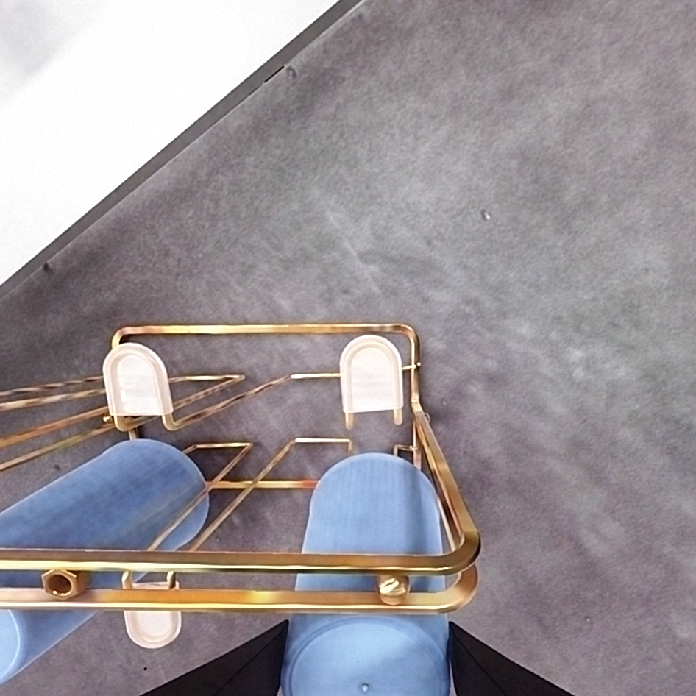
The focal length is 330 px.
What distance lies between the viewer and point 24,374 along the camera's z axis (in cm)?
28.2

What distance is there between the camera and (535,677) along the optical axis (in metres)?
0.068

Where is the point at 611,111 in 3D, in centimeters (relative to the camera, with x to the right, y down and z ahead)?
(17.6, -15.2, 22.3)

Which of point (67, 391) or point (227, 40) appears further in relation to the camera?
point (67, 391)

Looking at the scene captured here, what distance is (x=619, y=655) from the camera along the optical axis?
234 mm

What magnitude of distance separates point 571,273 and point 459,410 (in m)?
0.127

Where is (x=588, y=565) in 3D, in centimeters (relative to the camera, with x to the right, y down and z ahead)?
(20.7, 18.8, 23.5)

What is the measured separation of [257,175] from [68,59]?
14.0cm

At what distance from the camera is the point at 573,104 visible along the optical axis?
0.740 ft

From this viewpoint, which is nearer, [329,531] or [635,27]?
[329,531]

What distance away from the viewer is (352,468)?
7.23 inches

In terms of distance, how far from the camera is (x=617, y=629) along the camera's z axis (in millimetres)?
233

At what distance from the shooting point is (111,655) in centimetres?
29.1

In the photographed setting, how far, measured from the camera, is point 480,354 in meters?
0.239

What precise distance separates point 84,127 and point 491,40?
0.904ft

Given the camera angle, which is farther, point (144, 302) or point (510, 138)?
point (144, 302)

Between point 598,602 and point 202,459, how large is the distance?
362 mm
